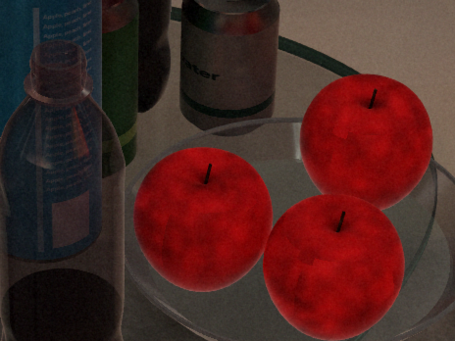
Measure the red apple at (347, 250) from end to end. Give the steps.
Physical size ≈ 7.7 cm
Opposite edges: (282, 316), (384, 214)
Size in the image = √((384 - 282)² + (316 - 214)²) = 144 px
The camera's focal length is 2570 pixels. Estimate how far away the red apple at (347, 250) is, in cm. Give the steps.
Distance = focal length × physical size / size in the image = 2570 × 7.7 / 144 = 137.4 cm
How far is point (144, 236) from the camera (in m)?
1.392
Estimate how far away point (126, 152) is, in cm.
149.3
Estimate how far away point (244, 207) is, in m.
1.382
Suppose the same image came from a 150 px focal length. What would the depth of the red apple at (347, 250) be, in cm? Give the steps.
Distance = focal length × physical size / size in the image = 150 × 7.7 / 144 = 8.0 cm
